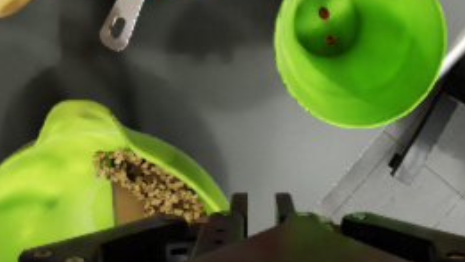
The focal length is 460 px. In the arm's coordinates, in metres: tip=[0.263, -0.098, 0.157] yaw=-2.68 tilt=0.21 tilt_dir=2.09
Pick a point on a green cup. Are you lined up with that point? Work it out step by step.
Green cup: pixel (401, 66)
Going straight down, the gripper lands at: (256, 121)
Error right in the image ≈ 0.080 m
Error up in the image ≈ 0.053 m
Image right, in the arm's axes = (cos(yaw), sin(yaw)) = (cos(-2.68), sin(-2.68)) = (-0.895, -0.445)
Image up, in the arm's axes = (-sin(yaw), cos(yaw)) = (0.445, -0.895)
Move = error right × image right + error up × image up = 0.080 × (-0.895, -0.445) + 0.053 × (0.445, -0.895) = (-0.048, -0.083) m
Target = tip + move = (0.263, -0.098) + (-0.048, -0.083) = (0.215, -0.181) m
Distance to move = √((-0.048)² + (-0.083)²) = 0.096 m
Lined up (within 0.02 m)? 0.096 ≥ 0.02, so no
